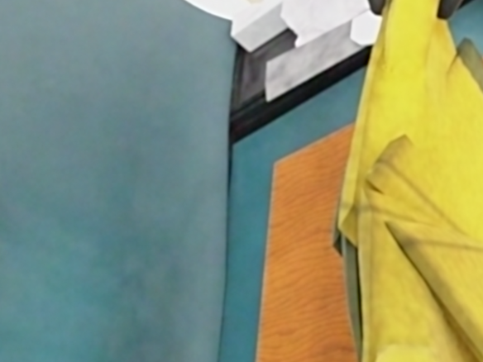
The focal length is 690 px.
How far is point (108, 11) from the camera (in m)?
0.686
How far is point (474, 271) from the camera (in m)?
0.163
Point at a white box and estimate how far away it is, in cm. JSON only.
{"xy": [250, 27], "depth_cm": 78.0}
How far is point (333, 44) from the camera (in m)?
0.665
